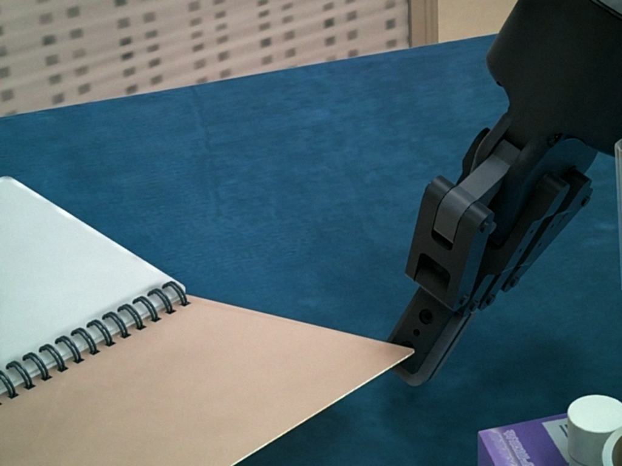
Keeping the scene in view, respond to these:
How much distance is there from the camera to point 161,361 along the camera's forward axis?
0.68 meters

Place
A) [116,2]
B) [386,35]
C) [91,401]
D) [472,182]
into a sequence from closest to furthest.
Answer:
[472,182], [91,401], [116,2], [386,35]

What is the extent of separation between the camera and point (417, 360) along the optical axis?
0.65m

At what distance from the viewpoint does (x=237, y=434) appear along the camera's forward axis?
23.58 inches

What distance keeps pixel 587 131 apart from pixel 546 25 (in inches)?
1.63

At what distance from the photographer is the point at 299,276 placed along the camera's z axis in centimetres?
76.1

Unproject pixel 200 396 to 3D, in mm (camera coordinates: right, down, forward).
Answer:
(-43, 64, 638)

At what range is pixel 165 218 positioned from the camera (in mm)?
813

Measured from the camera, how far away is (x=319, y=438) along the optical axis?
65.7 centimetres

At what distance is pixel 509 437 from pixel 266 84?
15.83 inches

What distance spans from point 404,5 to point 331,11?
0.08 m

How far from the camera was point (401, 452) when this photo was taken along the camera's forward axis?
2.123 feet

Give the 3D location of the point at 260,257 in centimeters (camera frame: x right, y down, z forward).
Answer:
(-2.4, 1.2, 77.7)

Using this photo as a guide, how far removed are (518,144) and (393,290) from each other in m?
0.17

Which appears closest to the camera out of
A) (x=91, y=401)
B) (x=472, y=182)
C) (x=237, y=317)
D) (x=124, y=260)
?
(x=472, y=182)

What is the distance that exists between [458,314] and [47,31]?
69.1 centimetres

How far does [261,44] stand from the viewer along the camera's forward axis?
137.4 centimetres

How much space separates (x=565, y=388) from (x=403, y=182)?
187mm

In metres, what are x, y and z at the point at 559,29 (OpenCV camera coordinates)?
(0.089, -0.073, 0.584)

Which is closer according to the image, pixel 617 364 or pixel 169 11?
pixel 617 364

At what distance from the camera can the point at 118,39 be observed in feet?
4.25

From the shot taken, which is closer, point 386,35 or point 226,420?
point 226,420

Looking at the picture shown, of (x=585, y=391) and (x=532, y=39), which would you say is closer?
(x=532, y=39)
